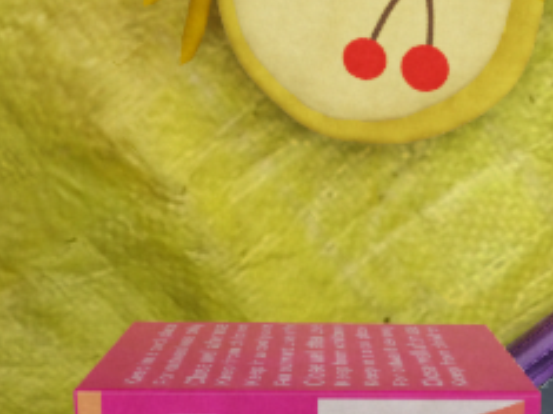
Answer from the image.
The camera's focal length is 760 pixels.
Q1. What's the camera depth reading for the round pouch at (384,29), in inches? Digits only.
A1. 8.6

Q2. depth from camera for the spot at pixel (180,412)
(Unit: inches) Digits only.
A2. 3.4

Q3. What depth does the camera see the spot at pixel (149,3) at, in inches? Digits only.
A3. 9.2

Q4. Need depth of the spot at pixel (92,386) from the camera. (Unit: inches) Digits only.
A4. 3.4

